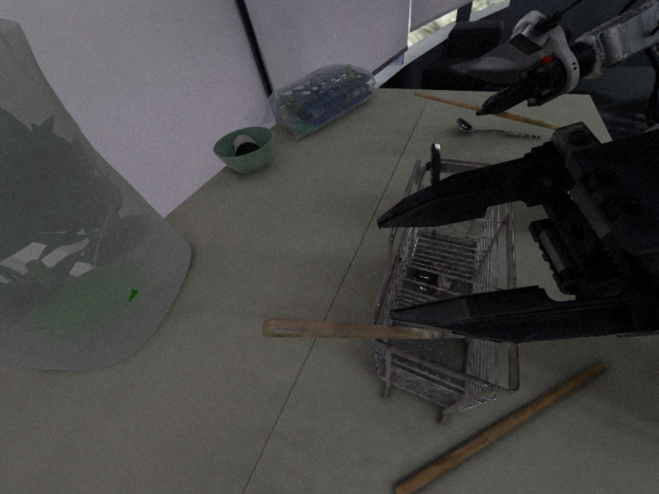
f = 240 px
1. How wide should I open the fingers to get around the clear plastic bag near x=313, y=101? Use cm. Tell me briefly.
Roughly 14.1 cm.
2. Give me the depth of the silver wire basket near x=452, y=252. Use cm. Tell me briefly.
Roughly 33.3 cm from the viewpoint.
3. what depth is the green bowl near x=265, y=152 at
Use cm. Tell me briefly.
Roughly 52.9 cm from the viewpoint.
